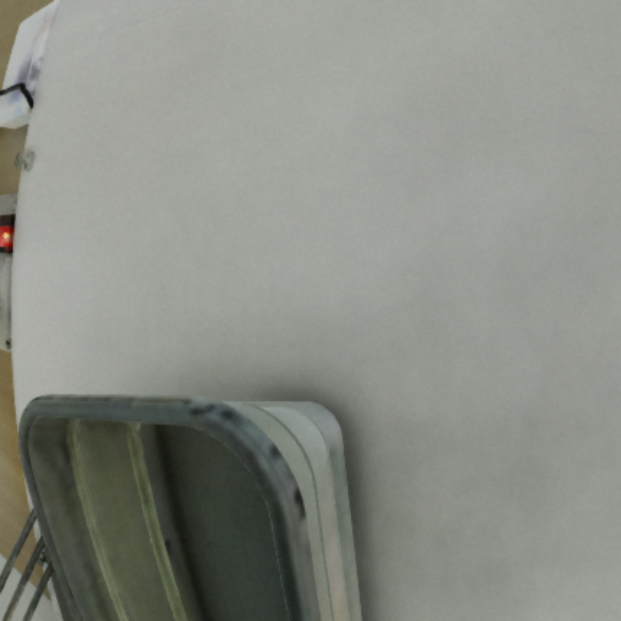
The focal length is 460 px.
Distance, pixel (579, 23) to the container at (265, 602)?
237 mm

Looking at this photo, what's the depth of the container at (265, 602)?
159 mm

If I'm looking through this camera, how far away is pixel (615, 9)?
96 mm

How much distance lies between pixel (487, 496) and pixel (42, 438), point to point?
147 mm

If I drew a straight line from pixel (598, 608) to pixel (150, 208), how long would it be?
220 mm

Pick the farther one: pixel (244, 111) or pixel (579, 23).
pixel (244, 111)

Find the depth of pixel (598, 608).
103 mm

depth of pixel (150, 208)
175 mm

